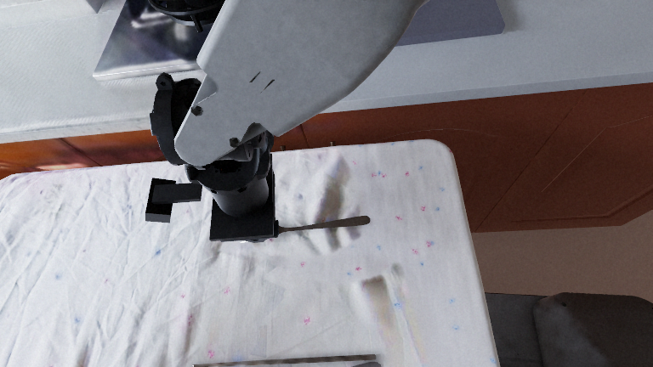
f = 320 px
Input: Tell me the distance between the thin metallic rod at pixel (347, 358) and point (331, 144).
Output: 37.5 cm.
Input: Can you measure point (318, 110) to point (173, 133)?
Output: 10.1 cm.
Input: What's the distance to the thin metallic rod at pixel (347, 358) from the camera position?
Output: 37.6 cm.
Input: Could you check which is nearer to the camera, point (173, 133) or point (309, 22)?
Output: Point (309, 22).
Input: What's the range from the camera to point (158, 93)?
Output: 22.3 cm.
